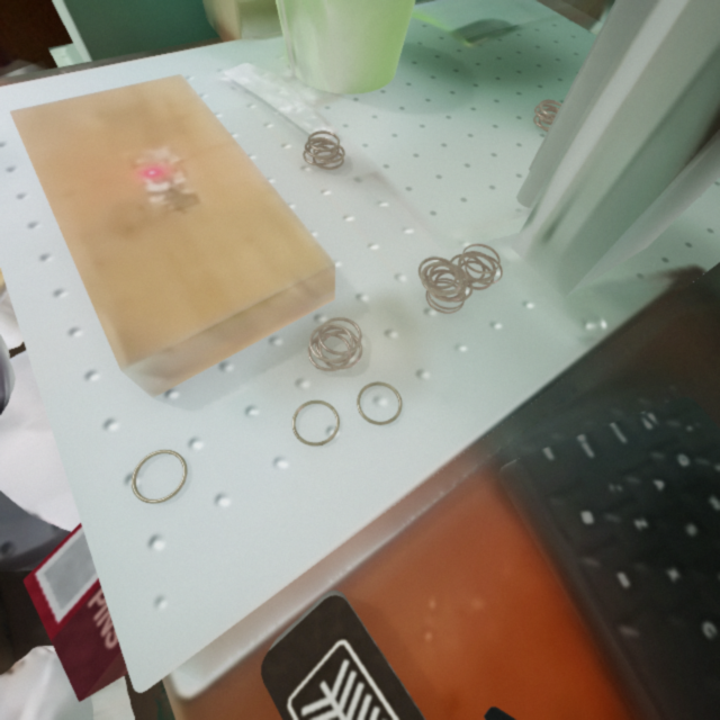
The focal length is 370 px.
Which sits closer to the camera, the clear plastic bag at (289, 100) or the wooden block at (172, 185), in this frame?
wooden block
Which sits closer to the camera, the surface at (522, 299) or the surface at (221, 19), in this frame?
surface at (522, 299)
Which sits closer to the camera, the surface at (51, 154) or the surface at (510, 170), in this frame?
surface at (51, 154)
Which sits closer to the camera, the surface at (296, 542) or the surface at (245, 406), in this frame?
surface at (296, 542)
